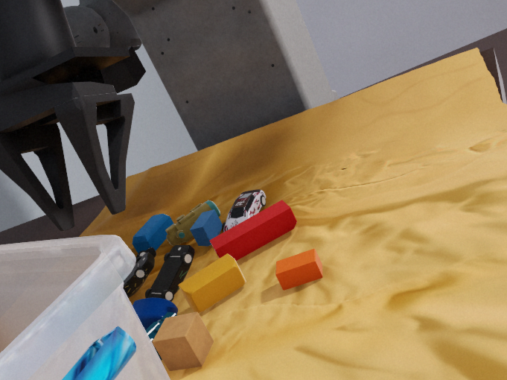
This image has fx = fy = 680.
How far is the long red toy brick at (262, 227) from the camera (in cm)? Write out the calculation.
Physical size: about 7.6 cm
Endpoints: (216, 253), (292, 211)
Apparent size = sqrt((292 - 216)^2 + (253 - 211)^2) = 87 px
Depth = focal length * physical size / apparent size = 680 * 7.6 / 87 = 59.4 cm
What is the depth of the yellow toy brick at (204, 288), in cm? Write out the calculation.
Physical size: about 5.1 cm
Endpoints: (186, 300), (238, 267)
Apparent size = sqrt((238 - 186)^2 + (300 - 267)^2) = 62 px
Depth = focal length * physical size / apparent size = 680 * 5.1 / 62 = 55.9 cm
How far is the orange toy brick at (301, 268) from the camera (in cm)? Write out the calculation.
Physical size: about 3.7 cm
Endpoints: (276, 277), (321, 262)
Apparent size = sqrt((321 - 276)^2 + (277 - 262)^2) = 47 px
Depth = focal length * physical size / apparent size = 680 * 3.7 / 47 = 53.5 cm
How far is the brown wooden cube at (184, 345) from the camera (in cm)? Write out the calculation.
Physical size: about 4.5 cm
Endpoints: (169, 317), (197, 367)
Apparent size = sqrt((197 - 169)^2 + (367 - 317)^2) = 57 px
Depth = focal length * physical size / apparent size = 680 * 4.5 / 57 = 53.7 cm
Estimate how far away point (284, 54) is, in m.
0.901
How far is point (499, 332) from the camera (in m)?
0.384
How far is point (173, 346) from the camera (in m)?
0.497
